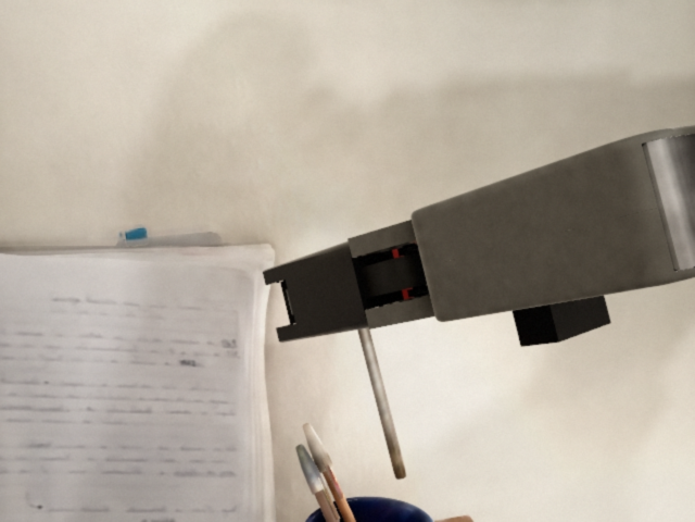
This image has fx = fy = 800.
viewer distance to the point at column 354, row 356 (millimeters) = 622
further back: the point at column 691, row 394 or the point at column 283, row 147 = point at column 691, row 394
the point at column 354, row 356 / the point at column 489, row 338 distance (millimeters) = 112
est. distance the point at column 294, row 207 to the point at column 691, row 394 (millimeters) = 394
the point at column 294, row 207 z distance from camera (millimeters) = 586
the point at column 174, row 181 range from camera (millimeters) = 563
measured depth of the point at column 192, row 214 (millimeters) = 571
